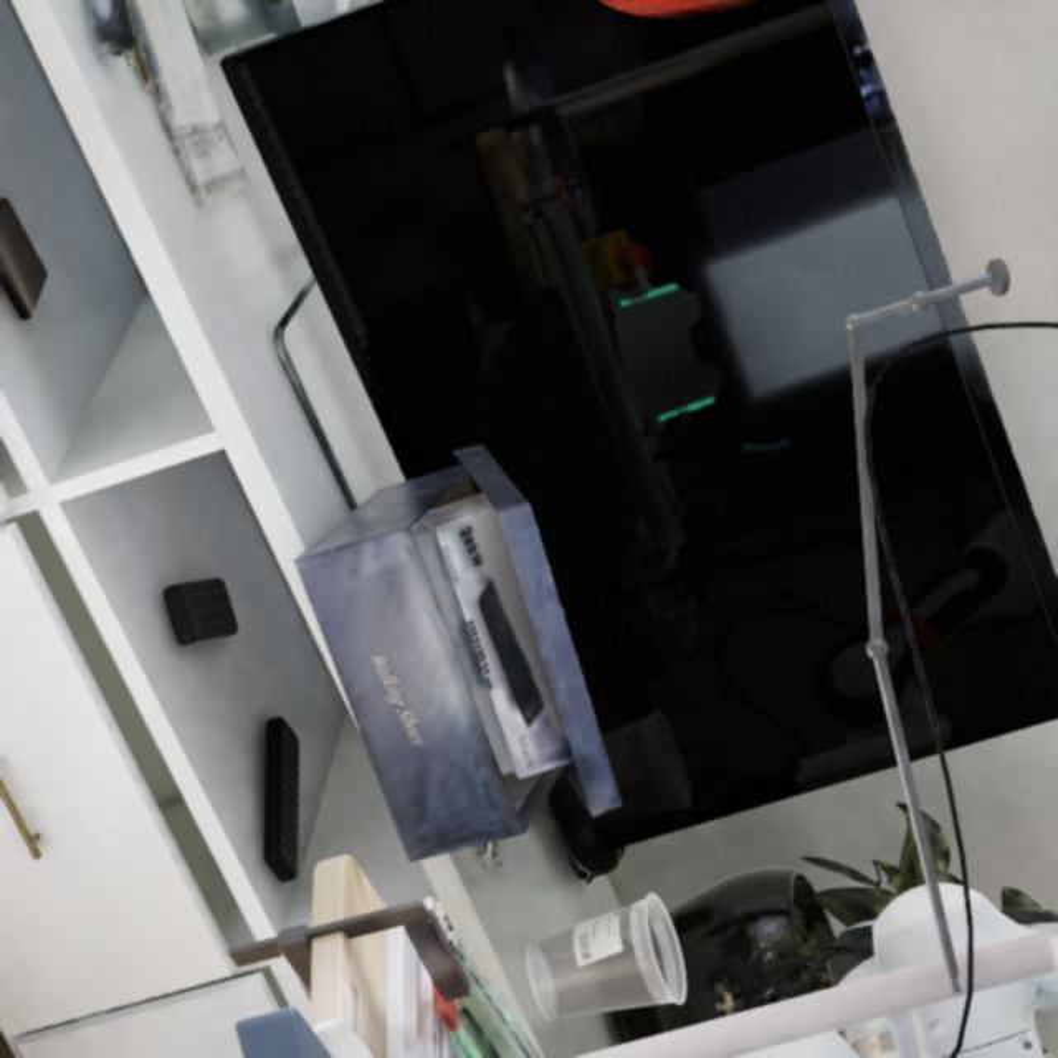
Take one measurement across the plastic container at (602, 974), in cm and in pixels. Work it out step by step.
Actual size ≈ 9.4 cm
Opposite edges: (593, 918), (616, 1009)
Size in the image = √((616 − 593)² + (1009 − 918)²) = 94 px
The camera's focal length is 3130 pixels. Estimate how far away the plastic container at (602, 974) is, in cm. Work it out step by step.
Depth = focal length × actual size ÷ size in the image = 3130 × 9.4 ÷ 94 = 313.0 cm
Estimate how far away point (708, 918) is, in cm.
336.1
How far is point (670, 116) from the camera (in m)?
2.952
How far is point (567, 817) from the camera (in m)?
3.313
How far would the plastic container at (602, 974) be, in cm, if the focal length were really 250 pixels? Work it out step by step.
Depth = focal length × actual size ÷ size in the image = 250 × 9.4 ÷ 94 = 25.0 cm
